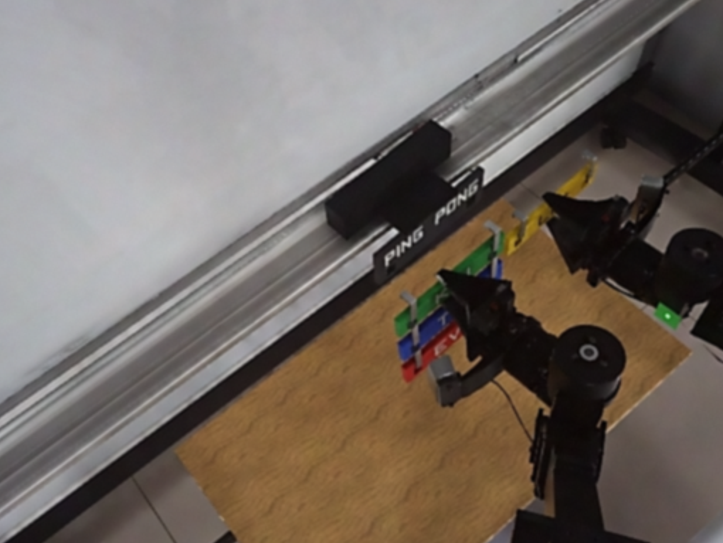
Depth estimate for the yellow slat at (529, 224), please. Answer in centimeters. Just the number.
95.0
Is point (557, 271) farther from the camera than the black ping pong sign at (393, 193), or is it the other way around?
point (557, 271)
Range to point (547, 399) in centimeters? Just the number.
78.1
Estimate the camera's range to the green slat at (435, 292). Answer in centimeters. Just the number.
84.4
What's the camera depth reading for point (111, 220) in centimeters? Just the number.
64.0
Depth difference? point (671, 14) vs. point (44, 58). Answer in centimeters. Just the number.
47.4
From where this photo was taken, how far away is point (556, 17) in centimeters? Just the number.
92.3
